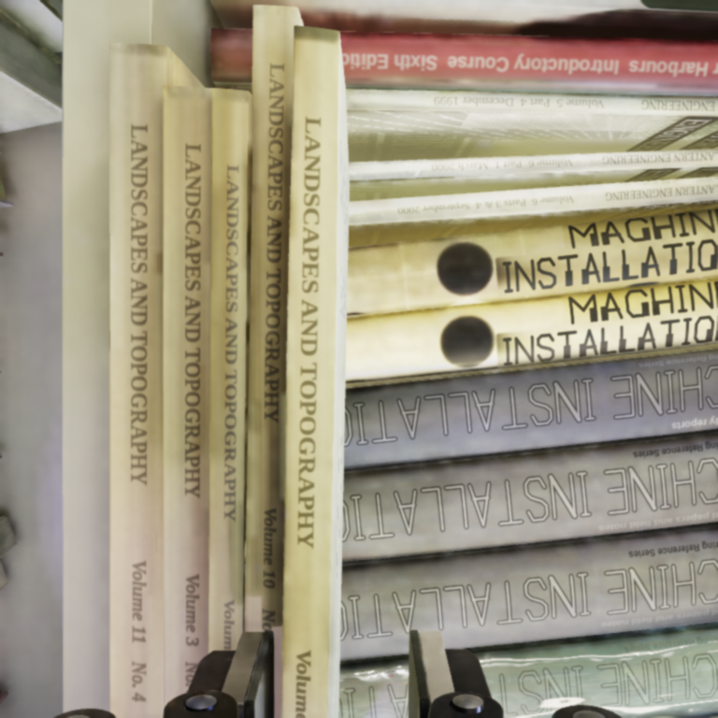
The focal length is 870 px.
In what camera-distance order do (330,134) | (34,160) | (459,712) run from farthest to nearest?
(34,160), (330,134), (459,712)

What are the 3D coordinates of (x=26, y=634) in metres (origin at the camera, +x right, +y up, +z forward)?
(-0.212, -0.175, 0.552)

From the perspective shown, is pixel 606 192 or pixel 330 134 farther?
pixel 606 192

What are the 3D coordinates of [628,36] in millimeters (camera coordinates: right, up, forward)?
(101, 121, 326)

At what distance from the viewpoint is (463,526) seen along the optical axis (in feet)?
1.23

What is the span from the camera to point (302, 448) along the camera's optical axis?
0.16m

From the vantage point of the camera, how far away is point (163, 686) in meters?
0.20

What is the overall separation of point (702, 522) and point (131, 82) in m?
0.30

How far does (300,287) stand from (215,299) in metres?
0.04

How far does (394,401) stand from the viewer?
37.2 centimetres

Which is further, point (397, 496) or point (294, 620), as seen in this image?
point (397, 496)

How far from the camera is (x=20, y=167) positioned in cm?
53.2

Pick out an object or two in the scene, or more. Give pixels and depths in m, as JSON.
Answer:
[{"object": "thin book", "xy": [315, 135], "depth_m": 0.159}]

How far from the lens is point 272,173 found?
0.20 metres

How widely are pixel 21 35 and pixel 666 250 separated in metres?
0.33

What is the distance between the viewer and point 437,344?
0.37 m

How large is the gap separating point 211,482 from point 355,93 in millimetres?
178

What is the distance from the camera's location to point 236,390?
0.20m
